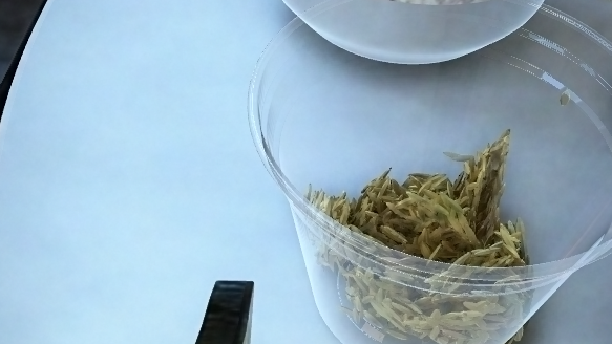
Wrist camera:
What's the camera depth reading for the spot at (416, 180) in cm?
22.2 centimeters
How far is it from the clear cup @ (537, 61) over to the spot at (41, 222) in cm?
15.2 centimeters
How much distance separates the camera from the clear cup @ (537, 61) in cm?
22.3 centimeters
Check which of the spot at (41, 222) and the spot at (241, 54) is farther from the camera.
the spot at (241, 54)
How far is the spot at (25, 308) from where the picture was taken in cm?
23.3 centimeters
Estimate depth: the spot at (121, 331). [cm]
22.9 centimeters
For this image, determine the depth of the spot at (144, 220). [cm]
25.6 centimeters
